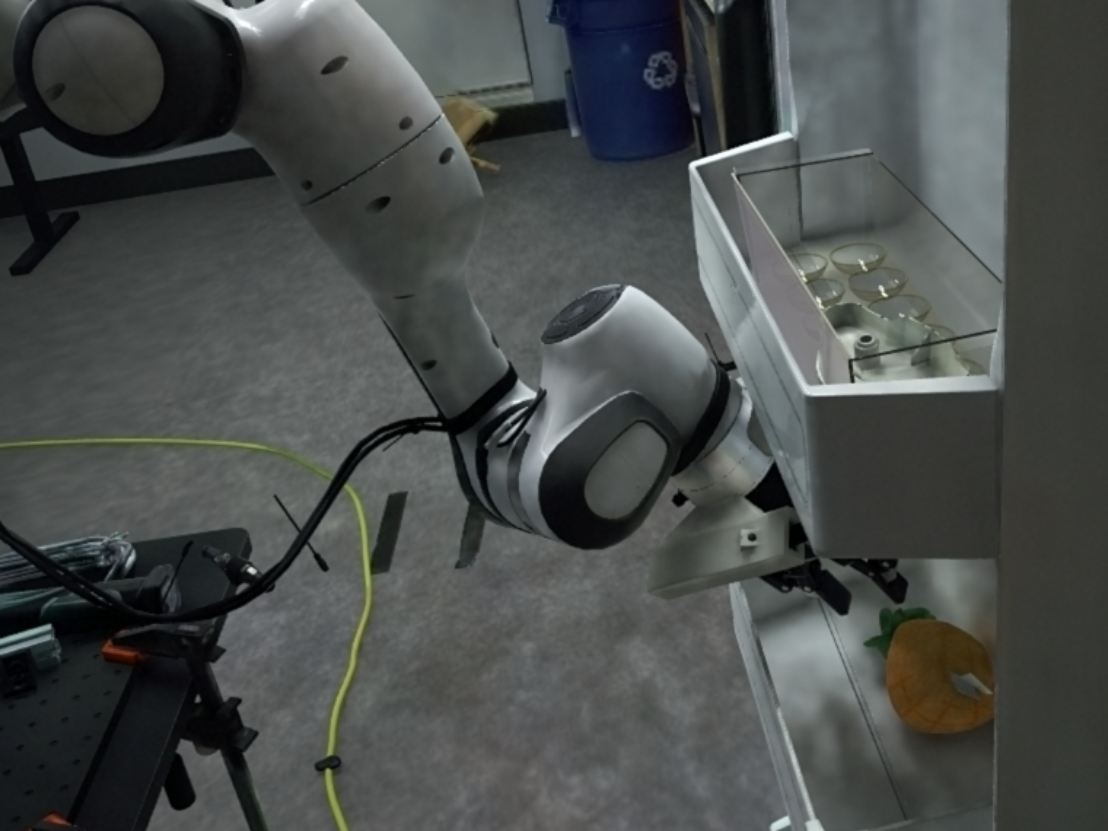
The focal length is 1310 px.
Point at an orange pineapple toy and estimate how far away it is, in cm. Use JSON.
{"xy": [926, 665], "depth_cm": 96.2}
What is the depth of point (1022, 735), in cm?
68.2
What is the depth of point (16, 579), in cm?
118.3
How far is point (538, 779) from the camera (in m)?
2.244
